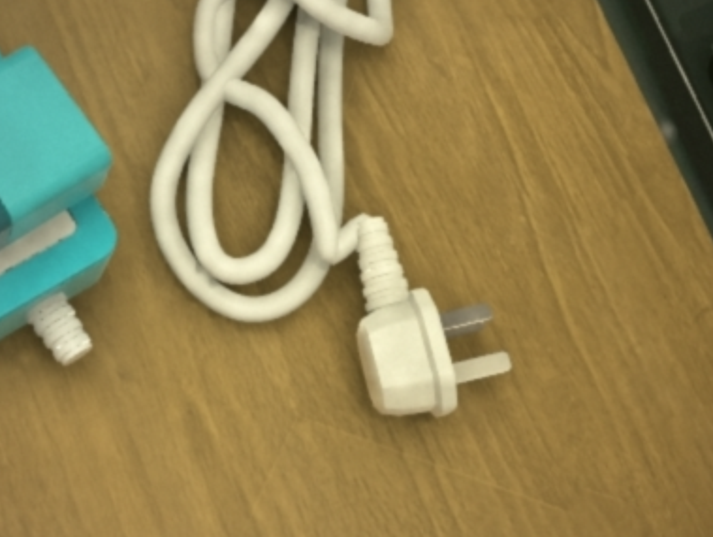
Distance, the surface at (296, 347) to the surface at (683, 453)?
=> 5.0 inches
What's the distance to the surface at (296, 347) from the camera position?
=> 18.5 inches
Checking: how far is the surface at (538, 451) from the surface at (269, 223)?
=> 4.2 inches
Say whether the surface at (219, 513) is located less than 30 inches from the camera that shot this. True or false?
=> true
